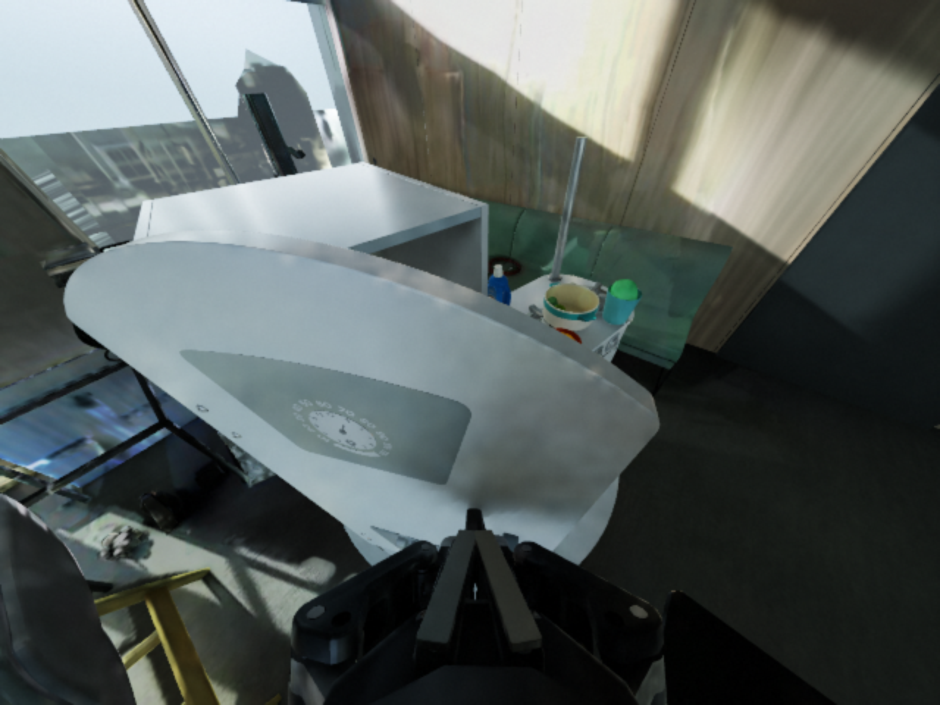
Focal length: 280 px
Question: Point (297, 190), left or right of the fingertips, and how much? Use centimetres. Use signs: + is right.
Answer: -19.7

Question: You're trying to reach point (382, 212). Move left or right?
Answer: left

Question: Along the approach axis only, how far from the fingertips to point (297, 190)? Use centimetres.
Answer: 10.0

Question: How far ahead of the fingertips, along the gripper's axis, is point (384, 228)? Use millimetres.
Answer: 17

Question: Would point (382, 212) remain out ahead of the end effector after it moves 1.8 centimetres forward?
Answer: Yes

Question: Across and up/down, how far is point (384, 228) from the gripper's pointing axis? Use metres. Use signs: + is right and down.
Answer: -0.070, -0.213

